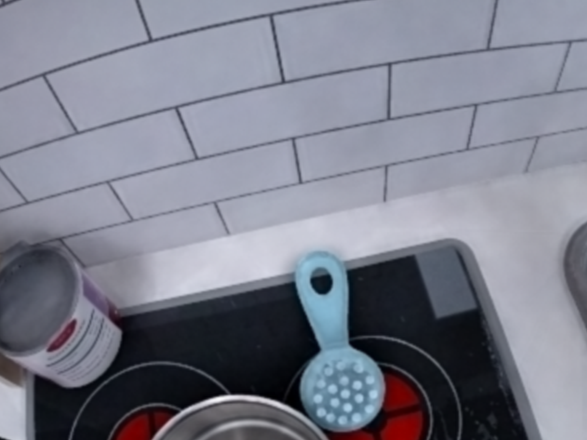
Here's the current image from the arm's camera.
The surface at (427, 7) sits 19.8 cm from the camera.
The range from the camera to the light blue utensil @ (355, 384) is 22.4 cm.
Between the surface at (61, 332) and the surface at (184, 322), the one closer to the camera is the surface at (61, 332).
